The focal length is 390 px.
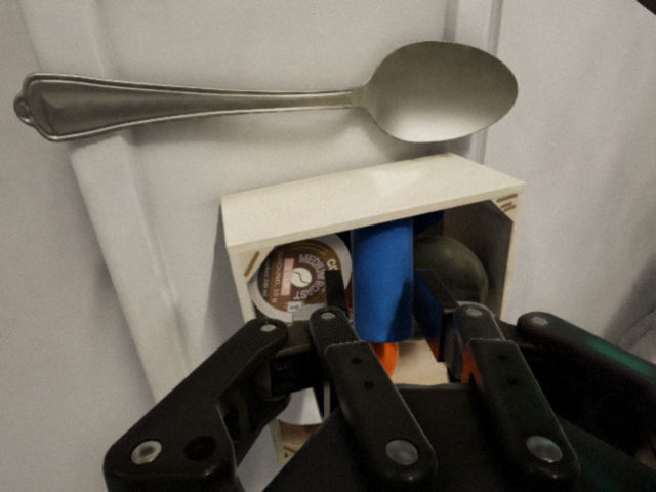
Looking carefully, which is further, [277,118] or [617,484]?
[277,118]

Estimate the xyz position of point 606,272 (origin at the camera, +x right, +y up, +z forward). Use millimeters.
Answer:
(397, -37, 558)

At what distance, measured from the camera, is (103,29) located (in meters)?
0.15

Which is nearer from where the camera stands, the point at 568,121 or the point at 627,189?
the point at 568,121

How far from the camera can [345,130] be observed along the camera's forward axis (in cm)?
20.3

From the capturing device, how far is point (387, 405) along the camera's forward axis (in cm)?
7.9

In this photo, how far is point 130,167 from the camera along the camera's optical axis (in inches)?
6.71

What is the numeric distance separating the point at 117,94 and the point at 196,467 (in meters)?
0.14

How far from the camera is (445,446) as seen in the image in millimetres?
77

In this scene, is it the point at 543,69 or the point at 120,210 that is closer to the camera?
the point at 120,210

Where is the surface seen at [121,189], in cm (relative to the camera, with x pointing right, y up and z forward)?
(-9.1, 2.5, 17.2)

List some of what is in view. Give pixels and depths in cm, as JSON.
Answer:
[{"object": "silver spoon", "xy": [436, 84], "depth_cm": 20.1}]

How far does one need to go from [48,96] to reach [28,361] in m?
0.27

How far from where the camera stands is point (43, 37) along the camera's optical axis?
0.14 meters

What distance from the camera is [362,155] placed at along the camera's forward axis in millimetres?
212

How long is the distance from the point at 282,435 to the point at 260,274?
0.304 ft

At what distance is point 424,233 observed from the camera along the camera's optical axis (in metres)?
0.24

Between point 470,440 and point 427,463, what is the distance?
0.060 feet
